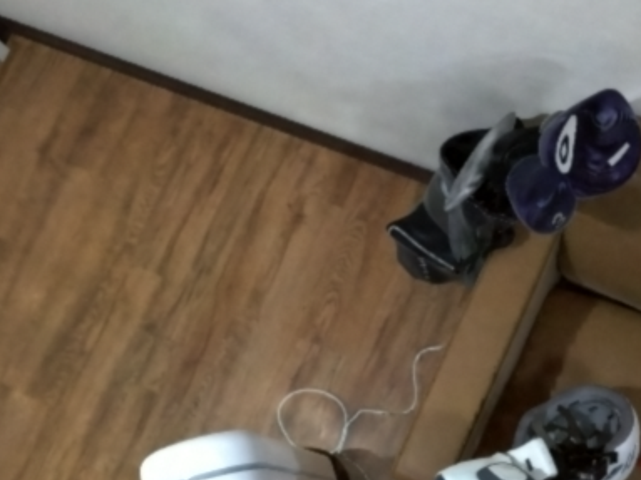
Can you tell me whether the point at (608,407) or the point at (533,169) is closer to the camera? point at (533,169)
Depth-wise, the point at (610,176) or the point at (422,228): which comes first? point at (610,176)
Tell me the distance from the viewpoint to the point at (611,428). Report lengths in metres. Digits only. 1.85
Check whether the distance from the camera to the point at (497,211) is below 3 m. Yes
